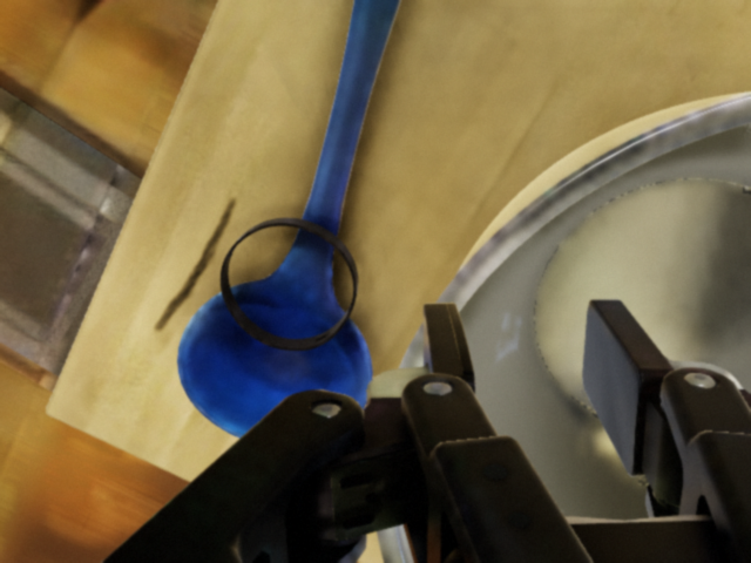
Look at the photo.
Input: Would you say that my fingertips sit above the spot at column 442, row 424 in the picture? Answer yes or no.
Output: Yes.
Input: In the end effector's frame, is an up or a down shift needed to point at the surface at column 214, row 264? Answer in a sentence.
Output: To aim directly at the surface at column 214, row 264, the end effector must shift, in its own frame, down.
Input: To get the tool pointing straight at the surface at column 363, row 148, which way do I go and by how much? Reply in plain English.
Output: 38 millimetres left and 9 millimetres up to line up with the surface at column 363, row 148.
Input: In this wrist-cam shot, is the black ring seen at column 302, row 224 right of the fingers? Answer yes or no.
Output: No
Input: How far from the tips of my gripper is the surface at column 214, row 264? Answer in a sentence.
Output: I'd put it at 221 millimetres.
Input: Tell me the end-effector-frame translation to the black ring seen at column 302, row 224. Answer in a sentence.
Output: The fingertips will meet the black ring seen at column 302, row 224 after a gripper-frame move of 64 millimetres left, 20 millimetres down and 160 millimetres forward.
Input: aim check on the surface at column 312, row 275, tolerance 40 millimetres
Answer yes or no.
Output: No
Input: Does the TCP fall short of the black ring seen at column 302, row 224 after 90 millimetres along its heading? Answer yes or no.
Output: Yes
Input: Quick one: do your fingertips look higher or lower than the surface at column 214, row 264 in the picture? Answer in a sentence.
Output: The fingertips are lower in the picture.
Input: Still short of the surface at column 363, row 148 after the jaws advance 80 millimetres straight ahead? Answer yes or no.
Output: Yes
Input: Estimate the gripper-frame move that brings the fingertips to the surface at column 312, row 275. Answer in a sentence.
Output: In gripper coordinates, the offset from the fingertips to the surface at column 312, row 275 is 61 millimetres left, 47 millimetres down and 170 millimetres forward.
